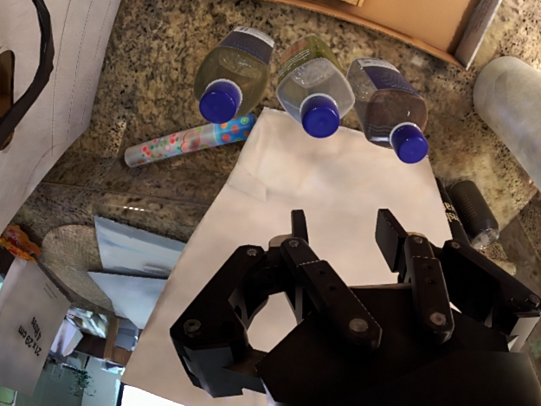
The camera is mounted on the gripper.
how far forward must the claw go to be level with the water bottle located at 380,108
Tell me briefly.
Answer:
Roughly 10.4 cm.
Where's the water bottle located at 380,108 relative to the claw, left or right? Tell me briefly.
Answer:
Looks like right.
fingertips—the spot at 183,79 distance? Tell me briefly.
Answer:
Looks like 31.2 cm.
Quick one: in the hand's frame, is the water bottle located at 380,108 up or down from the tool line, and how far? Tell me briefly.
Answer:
It's 6.4 cm up.
